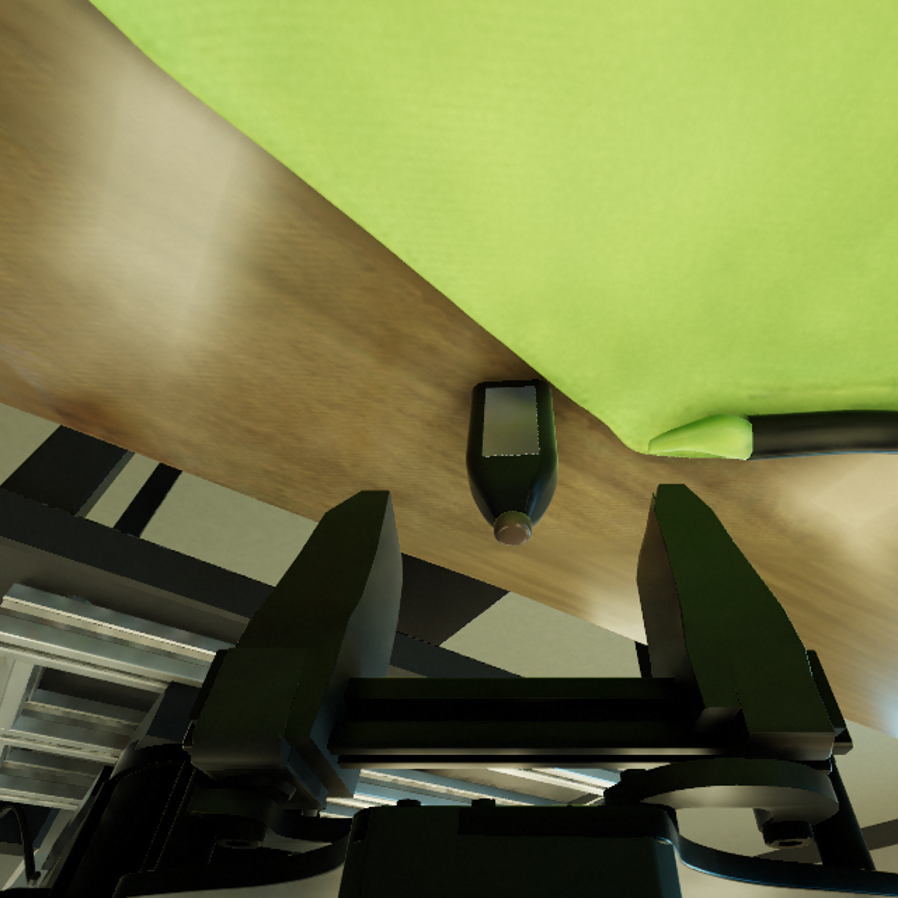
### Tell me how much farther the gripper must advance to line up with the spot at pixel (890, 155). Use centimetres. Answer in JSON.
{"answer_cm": 4.6}

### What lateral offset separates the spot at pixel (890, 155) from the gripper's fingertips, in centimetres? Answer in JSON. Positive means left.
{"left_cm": -7.5}

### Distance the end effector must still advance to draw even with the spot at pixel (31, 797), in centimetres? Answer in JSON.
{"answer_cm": 1.6}

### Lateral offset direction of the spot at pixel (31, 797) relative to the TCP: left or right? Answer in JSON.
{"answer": "left"}

